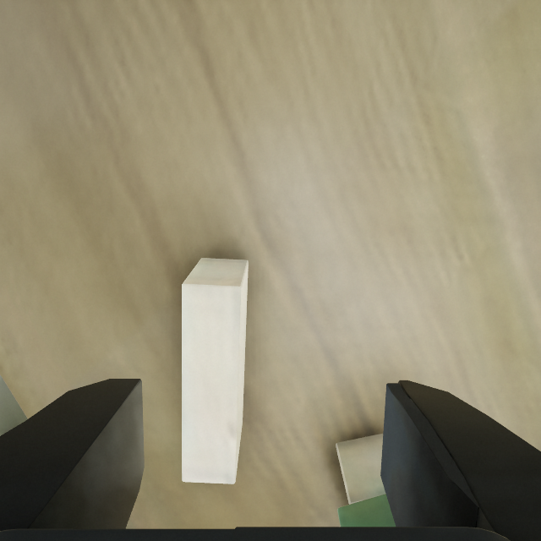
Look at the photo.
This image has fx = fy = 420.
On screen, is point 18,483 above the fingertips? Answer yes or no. no
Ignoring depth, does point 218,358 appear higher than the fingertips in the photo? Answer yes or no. yes
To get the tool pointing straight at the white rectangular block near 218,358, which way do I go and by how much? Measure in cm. 1.2cm to the left / 0.6cm up
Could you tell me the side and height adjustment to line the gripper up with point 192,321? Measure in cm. 1.8cm to the left / 1.6cm up
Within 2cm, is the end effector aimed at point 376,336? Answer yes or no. no
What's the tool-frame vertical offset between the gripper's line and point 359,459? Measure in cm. 3.9cm down
